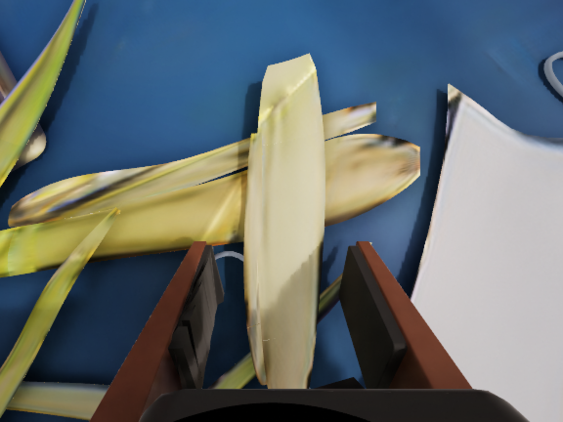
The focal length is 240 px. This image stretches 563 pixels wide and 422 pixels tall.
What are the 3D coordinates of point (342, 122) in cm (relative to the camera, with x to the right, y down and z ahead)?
(2.7, -4.0, 11.0)

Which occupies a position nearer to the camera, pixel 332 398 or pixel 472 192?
pixel 332 398

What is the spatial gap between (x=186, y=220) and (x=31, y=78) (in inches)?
3.37

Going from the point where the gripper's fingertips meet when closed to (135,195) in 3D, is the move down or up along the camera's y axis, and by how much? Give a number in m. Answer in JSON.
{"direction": "up", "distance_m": 0.029}

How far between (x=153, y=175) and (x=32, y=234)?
5.6 cm

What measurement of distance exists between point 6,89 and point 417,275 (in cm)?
19.4

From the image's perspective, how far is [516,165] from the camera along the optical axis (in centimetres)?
11.5

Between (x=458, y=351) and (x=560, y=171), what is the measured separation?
0.092 meters

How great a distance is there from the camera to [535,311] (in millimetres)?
109

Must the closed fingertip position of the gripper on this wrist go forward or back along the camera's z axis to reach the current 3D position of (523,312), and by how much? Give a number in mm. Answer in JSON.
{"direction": "forward", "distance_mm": 19}

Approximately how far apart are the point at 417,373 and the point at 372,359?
1.6cm

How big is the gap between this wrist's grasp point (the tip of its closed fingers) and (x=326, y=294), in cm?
2.3

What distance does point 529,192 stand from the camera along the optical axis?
114 millimetres

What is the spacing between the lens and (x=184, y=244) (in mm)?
101

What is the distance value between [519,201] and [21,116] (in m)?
0.216

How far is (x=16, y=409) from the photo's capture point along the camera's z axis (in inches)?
3.74

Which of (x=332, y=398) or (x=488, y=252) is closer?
(x=332, y=398)

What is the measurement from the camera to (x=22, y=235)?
0.096 meters

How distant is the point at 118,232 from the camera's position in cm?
9.8

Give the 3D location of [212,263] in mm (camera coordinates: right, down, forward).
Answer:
(-24, 18, 82)

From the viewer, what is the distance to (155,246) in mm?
101

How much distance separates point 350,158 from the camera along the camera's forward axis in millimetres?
105

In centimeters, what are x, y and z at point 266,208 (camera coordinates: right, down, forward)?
(-0.7, -0.1, 9.5)

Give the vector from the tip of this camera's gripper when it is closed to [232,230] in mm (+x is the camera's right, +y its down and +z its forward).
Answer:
(-20, -14, 10)

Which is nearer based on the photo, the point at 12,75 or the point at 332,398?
the point at 332,398
